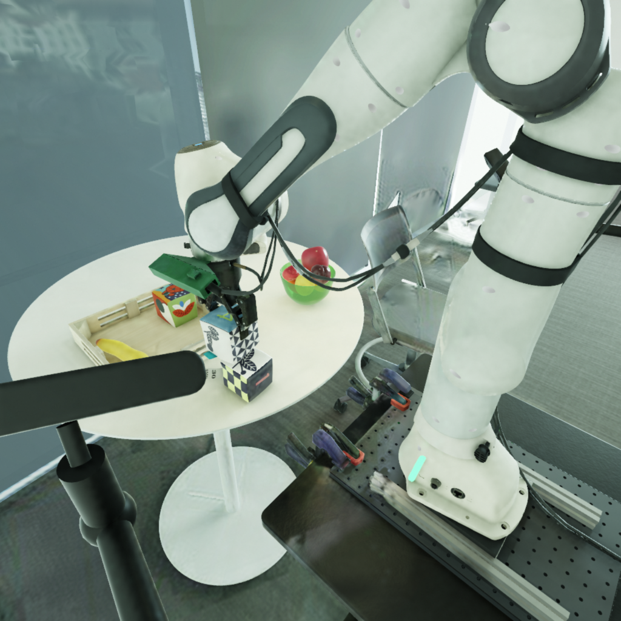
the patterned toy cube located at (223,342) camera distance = 78 centimetres
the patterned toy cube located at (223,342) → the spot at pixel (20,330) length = 62 centimetres
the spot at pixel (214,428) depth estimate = 80 centimetres
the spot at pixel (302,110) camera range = 44 centimetres
